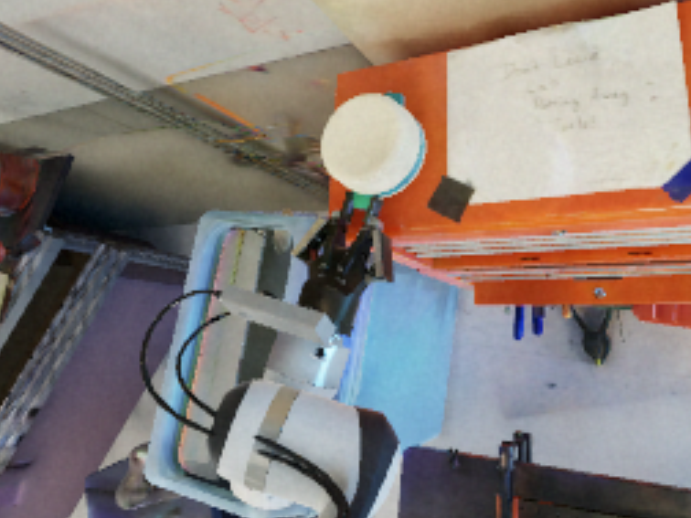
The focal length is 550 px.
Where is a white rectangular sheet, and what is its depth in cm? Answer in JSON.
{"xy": [568, 75], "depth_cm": 66.6}
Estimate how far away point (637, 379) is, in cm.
142.7
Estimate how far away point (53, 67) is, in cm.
97.8
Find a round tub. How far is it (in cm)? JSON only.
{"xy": [396, 143], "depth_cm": 64.5}
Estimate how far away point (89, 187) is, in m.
1.729
